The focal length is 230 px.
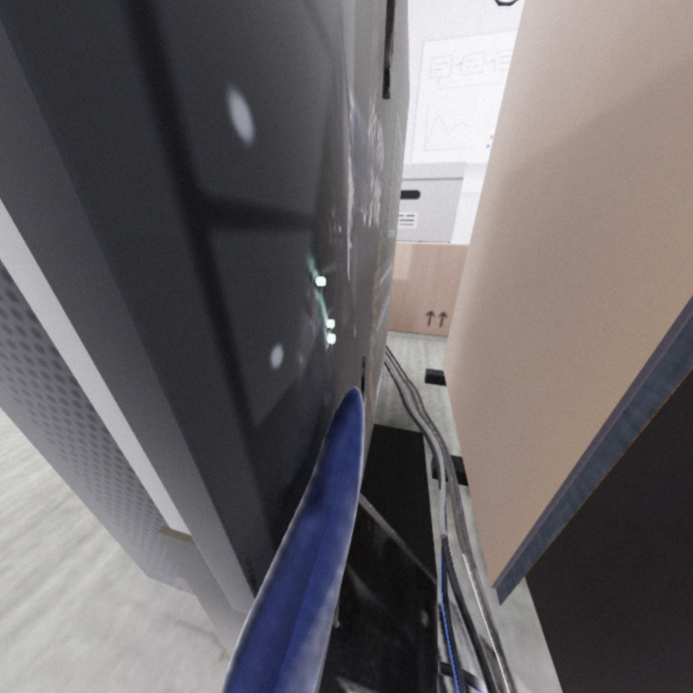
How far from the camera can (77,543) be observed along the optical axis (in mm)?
297

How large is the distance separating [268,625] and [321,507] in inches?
0.88

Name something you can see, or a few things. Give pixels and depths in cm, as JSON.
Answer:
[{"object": "blue disc", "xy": [283, 684], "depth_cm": 3.8}]

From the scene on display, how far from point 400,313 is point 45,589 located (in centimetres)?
88.9

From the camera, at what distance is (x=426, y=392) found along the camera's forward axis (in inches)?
21.68

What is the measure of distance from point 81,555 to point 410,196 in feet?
3.279

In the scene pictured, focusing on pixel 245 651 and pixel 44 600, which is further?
pixel 44 600

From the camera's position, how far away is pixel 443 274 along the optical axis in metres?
0.760

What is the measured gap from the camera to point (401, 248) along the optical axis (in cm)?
76.1

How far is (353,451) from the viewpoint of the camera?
0.081m

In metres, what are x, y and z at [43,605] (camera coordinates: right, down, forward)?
(-0.305, 0.264, 0.250)

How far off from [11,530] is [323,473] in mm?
516

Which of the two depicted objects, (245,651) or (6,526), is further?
(6,526)

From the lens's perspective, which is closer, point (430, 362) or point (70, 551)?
point (70, 551)

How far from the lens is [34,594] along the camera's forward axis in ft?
0.846

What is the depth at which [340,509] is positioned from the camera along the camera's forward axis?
6.5 cm

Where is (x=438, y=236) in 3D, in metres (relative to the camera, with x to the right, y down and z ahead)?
(0.321, -0.369, 0.750)

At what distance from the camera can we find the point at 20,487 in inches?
14.32
